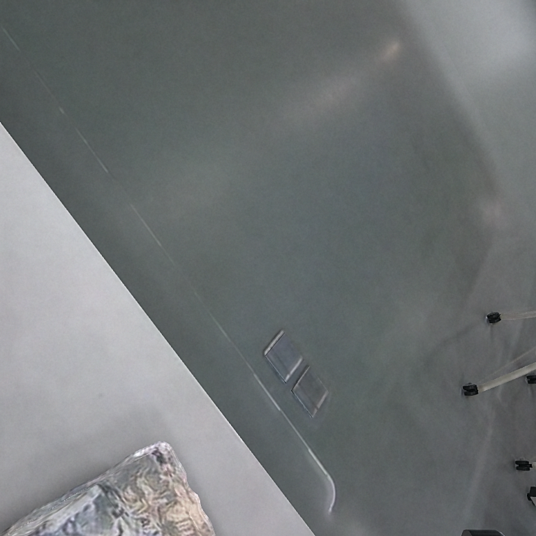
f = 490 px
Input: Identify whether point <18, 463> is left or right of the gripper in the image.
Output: left
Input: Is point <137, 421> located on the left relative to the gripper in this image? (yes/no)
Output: yes
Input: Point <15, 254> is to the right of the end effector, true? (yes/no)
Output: no
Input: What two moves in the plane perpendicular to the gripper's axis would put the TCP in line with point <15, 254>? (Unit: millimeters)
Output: 166 millimetres left; 78 millimetres down
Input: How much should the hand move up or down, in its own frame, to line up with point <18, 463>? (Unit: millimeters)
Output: 175 millimetres down
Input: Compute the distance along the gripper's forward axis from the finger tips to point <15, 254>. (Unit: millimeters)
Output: 234 millimetres
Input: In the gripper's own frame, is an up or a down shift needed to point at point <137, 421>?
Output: down
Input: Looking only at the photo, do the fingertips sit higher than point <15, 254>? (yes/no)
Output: no
